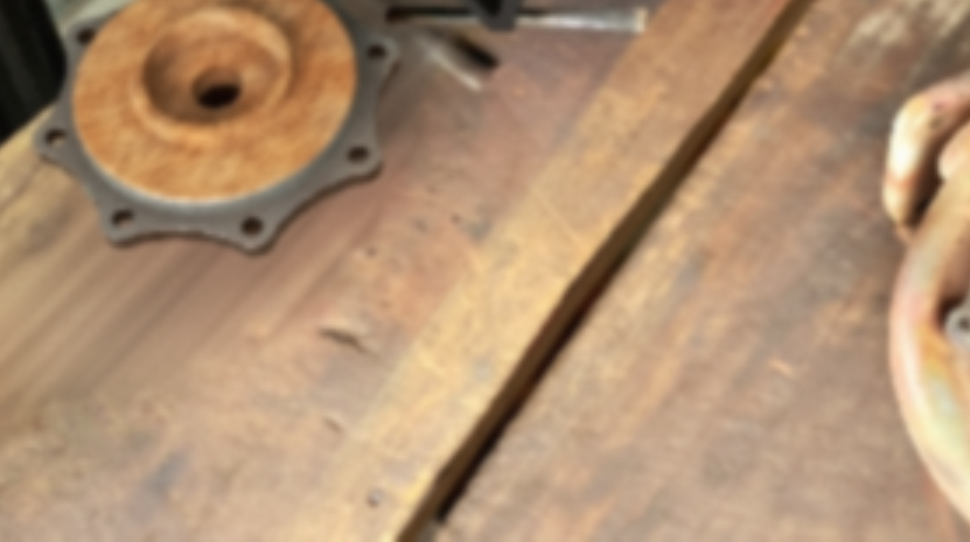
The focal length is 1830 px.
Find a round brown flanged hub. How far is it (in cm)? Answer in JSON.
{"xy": [201, 71], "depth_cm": 98.3}
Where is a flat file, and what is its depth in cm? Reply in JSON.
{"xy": [607, 19], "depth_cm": 101.1}
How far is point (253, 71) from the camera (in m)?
0.98
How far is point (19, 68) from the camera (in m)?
1.61
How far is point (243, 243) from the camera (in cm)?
92.4
